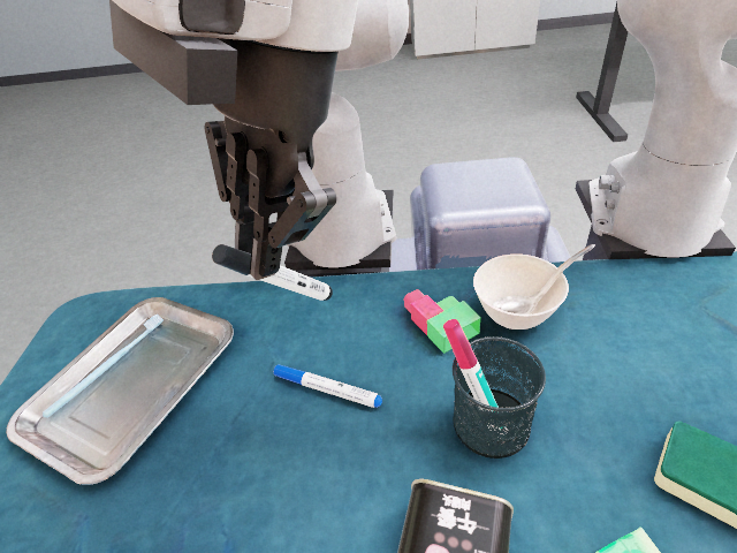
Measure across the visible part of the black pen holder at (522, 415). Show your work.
True span ≈ 12.9 cm
Edges: (499, 337), (499, 458)
Span in the image = 458 - 337 = 121 px
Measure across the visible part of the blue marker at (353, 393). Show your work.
True span ≈ 10.6 cm
Edges: (301, 378), (382, 402)
Span in the image = sqrt((382 - 301)^2 + (402 - 378)^2) = 84 px
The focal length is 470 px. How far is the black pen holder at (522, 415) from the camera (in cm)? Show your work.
Distance from the camera = focal length * true span / span in the image = 470 * 12.9 / 121 = 50.1 cm
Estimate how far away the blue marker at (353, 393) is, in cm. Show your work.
Distance from the camera = focal length * true span / span in the image = 470 * 10.6 / 84 = 59.3 cm
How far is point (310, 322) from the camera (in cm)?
68.0
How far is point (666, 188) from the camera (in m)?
0.645
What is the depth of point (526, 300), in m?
0.655
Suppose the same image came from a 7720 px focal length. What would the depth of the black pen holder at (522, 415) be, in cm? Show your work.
Distance from the camera = focal length * true span / span in the image = 7720 * 12.9 / 121 = 823.0 cm
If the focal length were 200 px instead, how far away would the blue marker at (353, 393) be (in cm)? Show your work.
Distance from the camera = focal length * true span / span in the image = 200 * 10.6 / 84 = 25.2 cm
